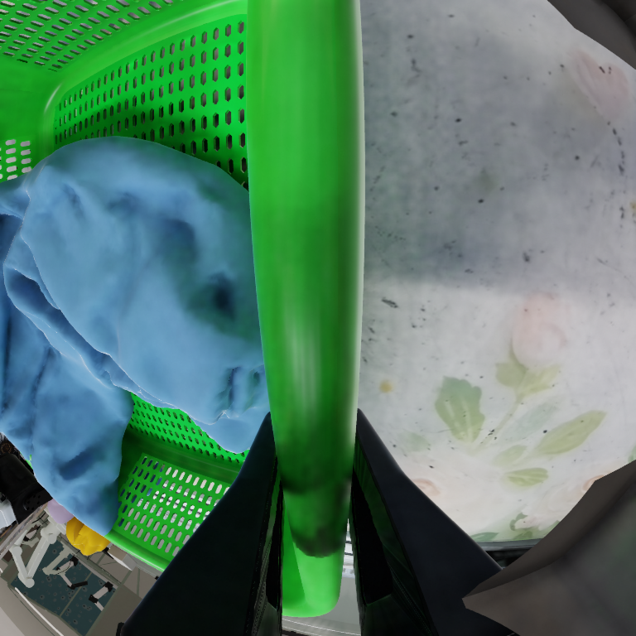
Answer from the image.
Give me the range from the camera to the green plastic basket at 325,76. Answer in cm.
Maybe 3.3cm.
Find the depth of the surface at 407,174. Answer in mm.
Roughly 124mm.
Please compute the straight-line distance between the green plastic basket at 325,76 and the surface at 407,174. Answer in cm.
I get 10.3cm.
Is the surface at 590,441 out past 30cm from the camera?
no
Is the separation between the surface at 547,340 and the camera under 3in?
no
